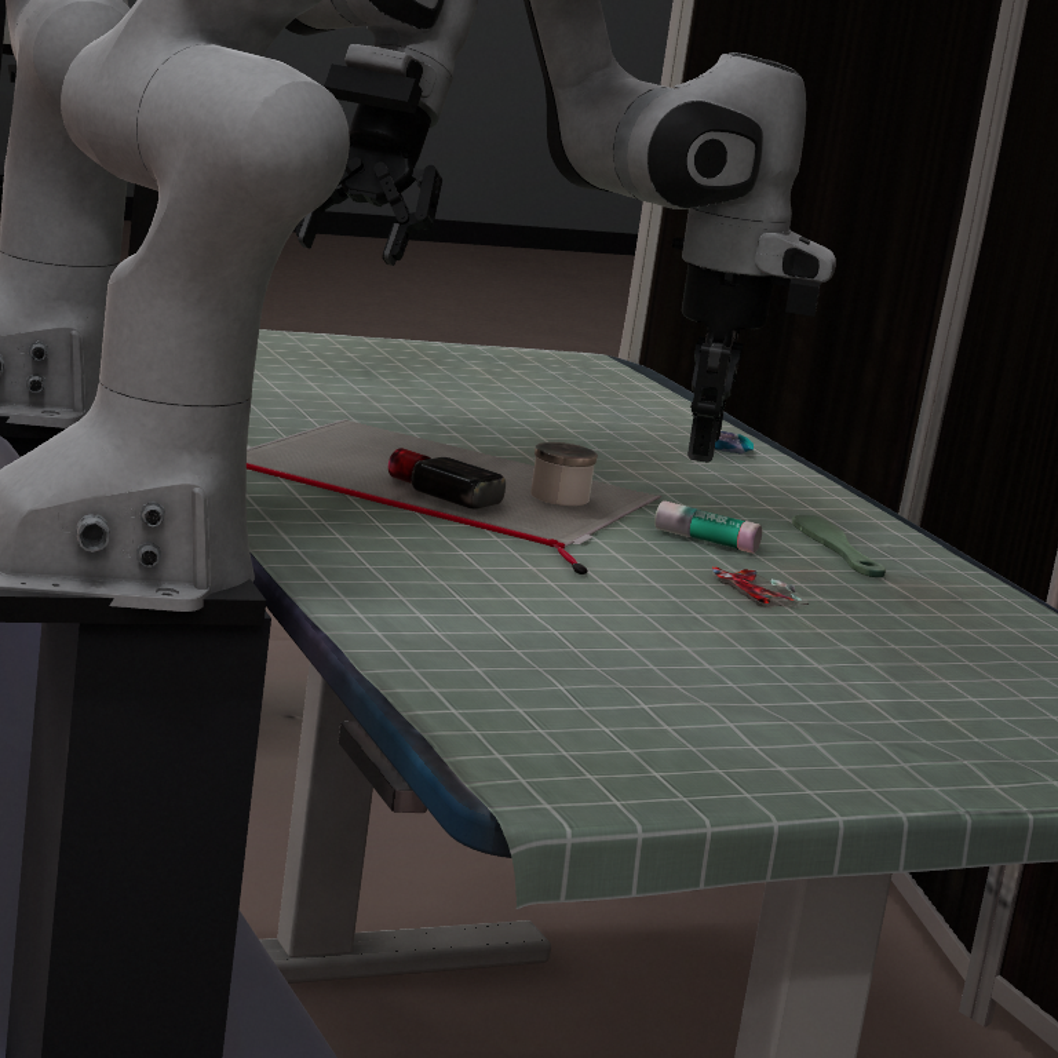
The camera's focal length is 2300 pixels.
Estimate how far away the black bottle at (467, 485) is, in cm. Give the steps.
Actual size ≈ 8.4 cm
Edge pixels: (413, 468), (503, 497)
Apparent size = sqrt((503 - 413)^2 + (497 - 468)^2) = 95 px
Distance from the camera = focal length * actual size / apparent size = 2300 * 8.4 / 95 = 203.4 cm
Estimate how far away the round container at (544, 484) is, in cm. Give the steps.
Actual size ≈ 5.4 cm
Edge pixels: (531, 479), (590, 486)
Apparent size = sqrt((590 - 531)^2 + (486 - 479)^2) = 59 px
Distance from the camera = focal length * actual size / apparent size = 2300 * 5.4 / 59 = 210.5 cm
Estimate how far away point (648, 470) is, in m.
2.276
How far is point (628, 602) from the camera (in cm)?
184.1
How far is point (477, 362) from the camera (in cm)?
266.1
